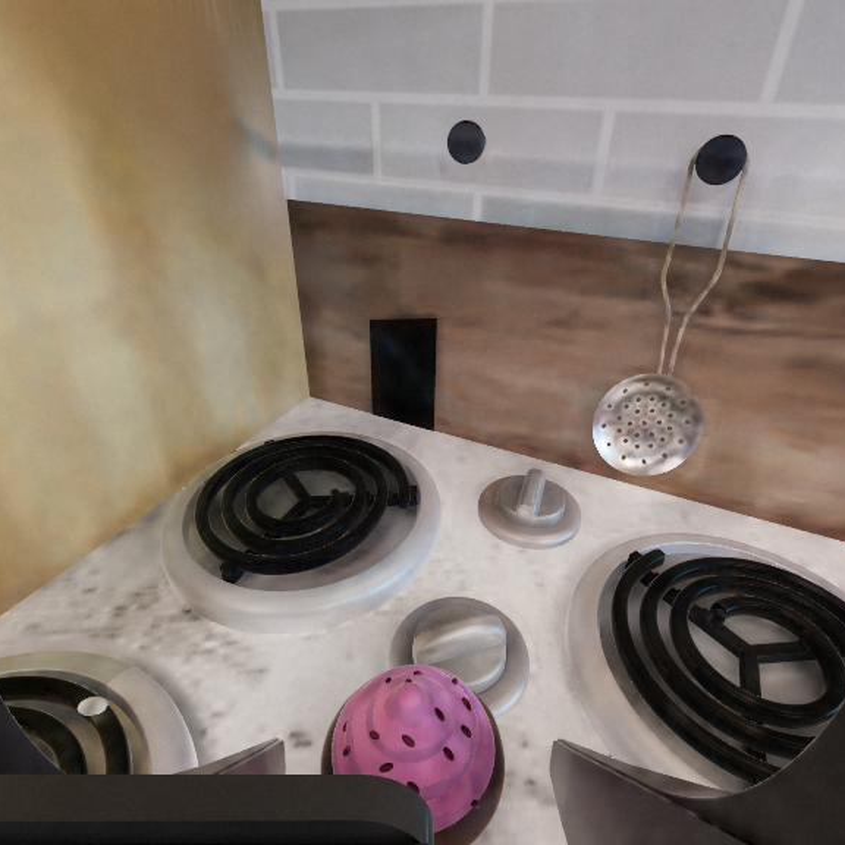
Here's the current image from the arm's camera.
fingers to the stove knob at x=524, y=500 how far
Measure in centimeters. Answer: 13.5 centimetres
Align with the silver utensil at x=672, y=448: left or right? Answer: right
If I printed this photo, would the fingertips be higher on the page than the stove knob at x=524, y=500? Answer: no
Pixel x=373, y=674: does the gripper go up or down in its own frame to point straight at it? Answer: down
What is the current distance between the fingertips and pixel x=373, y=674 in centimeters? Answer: 6.0 centimetres
